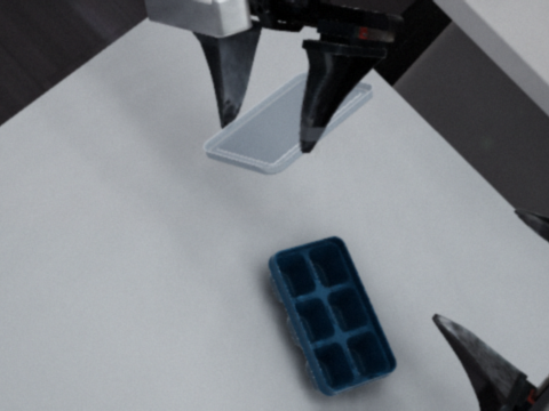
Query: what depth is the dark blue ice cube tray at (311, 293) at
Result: 81.3 cm
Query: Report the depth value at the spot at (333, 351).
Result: 81.2 cm
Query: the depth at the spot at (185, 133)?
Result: 86.2 cm
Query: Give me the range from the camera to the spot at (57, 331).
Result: 75.7 cm
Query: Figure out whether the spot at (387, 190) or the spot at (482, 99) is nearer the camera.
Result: the spot at (387, 190)
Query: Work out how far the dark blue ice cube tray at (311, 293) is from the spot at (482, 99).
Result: 47.9 cm
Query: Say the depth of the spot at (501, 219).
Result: 94.4 cm
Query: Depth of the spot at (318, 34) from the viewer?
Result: 95.4 cm
